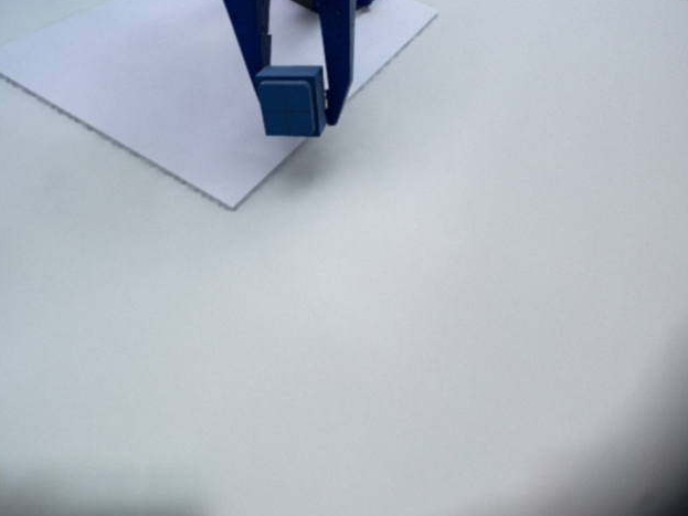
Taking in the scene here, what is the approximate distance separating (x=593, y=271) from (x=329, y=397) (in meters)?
0.17

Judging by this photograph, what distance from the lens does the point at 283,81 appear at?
0.579 feet

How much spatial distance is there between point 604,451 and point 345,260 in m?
0.14

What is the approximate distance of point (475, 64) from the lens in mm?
303

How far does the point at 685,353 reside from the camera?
18.5 cm

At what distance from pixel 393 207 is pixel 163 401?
0.498 ft

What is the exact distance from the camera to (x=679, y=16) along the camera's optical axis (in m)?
0.41

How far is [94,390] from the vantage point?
0.472 feet

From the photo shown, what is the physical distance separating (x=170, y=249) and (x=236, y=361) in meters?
0.07

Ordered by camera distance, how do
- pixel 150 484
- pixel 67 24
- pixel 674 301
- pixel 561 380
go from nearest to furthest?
pixel 150 484
pixel 561 380
pixel 674 301
pixel 67 24

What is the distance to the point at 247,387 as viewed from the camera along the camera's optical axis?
152 mm

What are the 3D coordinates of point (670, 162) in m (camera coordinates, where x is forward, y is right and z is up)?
(0.266, 0.245, 0.071)

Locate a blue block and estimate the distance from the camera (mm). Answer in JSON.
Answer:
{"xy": [298, 87], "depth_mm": 173}

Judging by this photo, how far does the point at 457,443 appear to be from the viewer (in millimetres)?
150

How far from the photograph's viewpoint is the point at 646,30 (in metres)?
0.38

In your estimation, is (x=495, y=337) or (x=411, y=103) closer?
(x=495, y=337)

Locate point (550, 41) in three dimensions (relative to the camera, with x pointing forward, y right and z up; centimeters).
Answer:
(34.0, 19.8, 20.8)

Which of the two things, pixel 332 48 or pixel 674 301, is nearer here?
pixel 332 48
